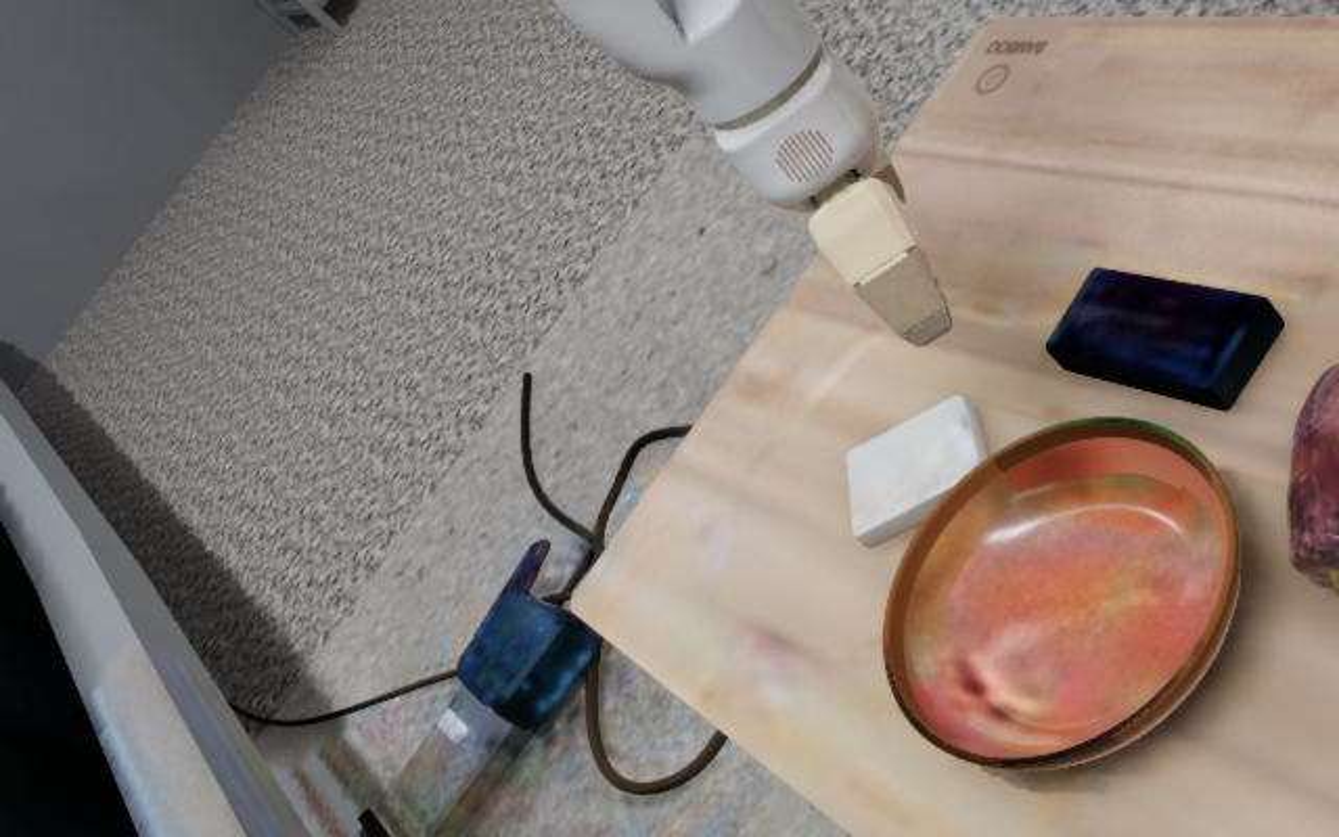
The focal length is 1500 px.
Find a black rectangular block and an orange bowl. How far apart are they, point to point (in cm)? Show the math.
Black rectangular block: pixel (1114, 319), depth ≈ 90.3 cm
Orange bowl: pixel (1095, 639), depth ≈ 80.2 cm
Gap in the image plane ≈ 18.2 cm
Depth gap = 90.3 - 80.2 = 10.1 cm
Total distance = √(gap in the image plane² + depth gap²) = √(18.2² + 10.1²) = 20.8 cm
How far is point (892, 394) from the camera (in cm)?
104.7
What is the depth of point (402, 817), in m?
1.91
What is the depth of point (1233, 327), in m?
0.84
